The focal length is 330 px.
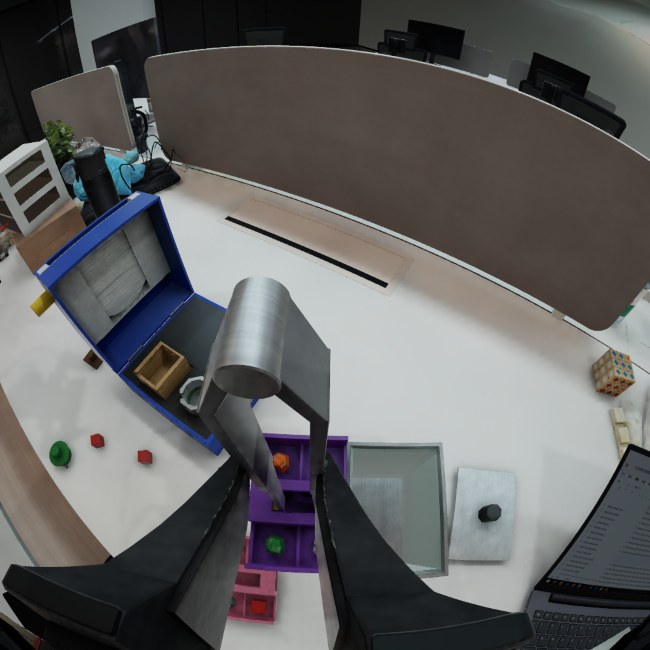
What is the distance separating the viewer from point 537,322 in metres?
0.52

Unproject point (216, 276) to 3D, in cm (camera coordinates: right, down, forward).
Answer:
(-19.1, -8.5, 56.0)

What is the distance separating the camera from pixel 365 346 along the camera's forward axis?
0.48m

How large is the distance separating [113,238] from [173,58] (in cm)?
57.0

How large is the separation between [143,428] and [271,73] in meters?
0.63

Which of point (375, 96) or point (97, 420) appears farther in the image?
point (375, 96)

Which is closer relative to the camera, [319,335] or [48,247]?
[319,335]

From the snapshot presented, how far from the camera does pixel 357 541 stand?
2.52 inches

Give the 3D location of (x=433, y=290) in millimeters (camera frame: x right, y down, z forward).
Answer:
(188, -60, 556)

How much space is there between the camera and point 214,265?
22.69 inches

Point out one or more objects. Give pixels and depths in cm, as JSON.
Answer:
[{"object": "cover", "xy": [494, 515], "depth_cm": 30.2}, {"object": "rack", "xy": [32, 171], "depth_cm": 46.4}]

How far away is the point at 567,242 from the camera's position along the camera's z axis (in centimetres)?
42.4

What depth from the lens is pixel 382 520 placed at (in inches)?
12.95

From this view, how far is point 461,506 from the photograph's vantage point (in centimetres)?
33.1

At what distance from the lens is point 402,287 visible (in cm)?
55.6

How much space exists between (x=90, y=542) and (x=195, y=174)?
4.271 feet

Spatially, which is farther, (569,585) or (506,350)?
(506,350)

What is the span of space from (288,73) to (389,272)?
1.357 feet
